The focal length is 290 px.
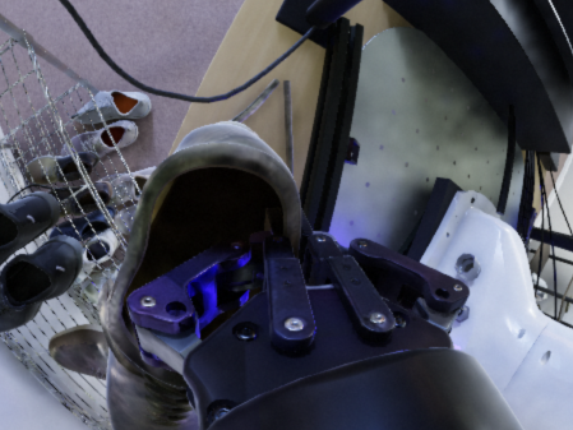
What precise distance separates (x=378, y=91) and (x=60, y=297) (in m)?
1.034

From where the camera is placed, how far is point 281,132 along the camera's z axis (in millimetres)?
244

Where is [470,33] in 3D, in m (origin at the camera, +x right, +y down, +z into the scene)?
(0.211, -0.188, 0.234)

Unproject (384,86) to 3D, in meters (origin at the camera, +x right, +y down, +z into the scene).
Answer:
(0.103, -0.127, 0.266)

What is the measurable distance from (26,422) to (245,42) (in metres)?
0.796

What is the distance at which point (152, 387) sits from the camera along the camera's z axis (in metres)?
0.112

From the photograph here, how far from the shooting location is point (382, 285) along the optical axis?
5.01 inches

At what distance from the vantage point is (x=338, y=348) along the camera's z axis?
7.7 cm

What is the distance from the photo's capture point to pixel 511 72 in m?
0.250

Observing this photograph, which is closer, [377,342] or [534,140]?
[377,342]

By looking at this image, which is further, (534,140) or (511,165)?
(534,140)

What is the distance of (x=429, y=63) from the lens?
28.3cm

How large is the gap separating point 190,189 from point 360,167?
174 millimetres

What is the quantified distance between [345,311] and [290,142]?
146 millimetres

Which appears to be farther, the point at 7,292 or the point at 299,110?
the point at 7,292

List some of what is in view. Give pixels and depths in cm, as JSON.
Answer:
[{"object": "running shoe", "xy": [115, 109], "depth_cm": 77.7}, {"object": "black sneaker", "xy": [61, 254], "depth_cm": 35.1}]

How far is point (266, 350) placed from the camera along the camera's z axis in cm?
7.5

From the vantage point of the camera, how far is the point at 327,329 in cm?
8.4
